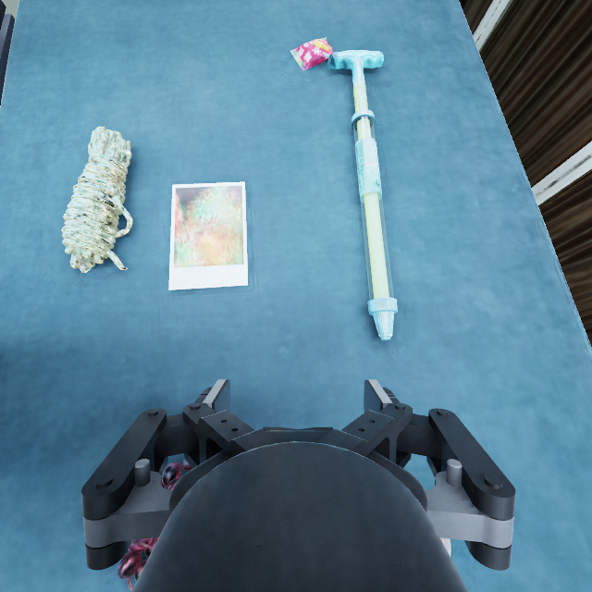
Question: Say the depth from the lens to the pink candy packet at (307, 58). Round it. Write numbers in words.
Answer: Forty-six centimetres

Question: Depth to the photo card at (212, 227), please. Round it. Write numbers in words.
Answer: Thirty-eight centimetres

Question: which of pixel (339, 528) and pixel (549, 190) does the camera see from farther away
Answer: Pixel (549, 190)

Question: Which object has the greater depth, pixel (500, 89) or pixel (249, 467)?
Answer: Pixel (500, 89)

